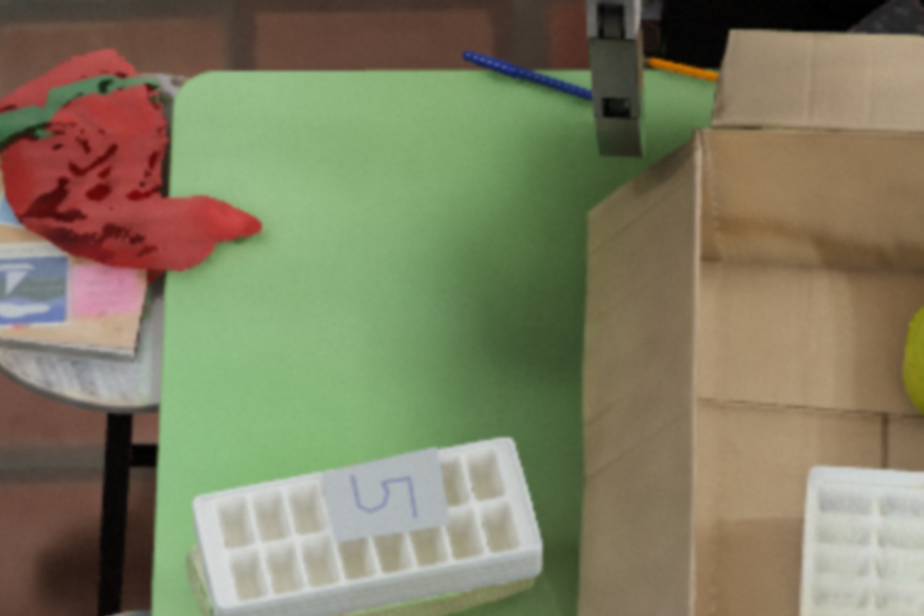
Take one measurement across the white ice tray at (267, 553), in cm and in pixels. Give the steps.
True size ≈ 9.7 cm
Opposite edges: (203, 557), (331, 531)
Apparent size = √((331 - 203)² + (557 - 531)²) = 131 px
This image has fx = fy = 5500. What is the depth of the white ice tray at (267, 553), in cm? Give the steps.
Distance = focal length · true size / apparent size = 5500 · 9.7 / 131 = 407.3 cm
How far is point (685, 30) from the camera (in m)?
4.932
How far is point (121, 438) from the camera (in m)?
4.472
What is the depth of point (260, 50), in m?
5.290
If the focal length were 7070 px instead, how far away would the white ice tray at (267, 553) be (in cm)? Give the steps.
Distance = focal length · true size / apparent size = 7070 · 9.7 / 131 = 523.5 cm
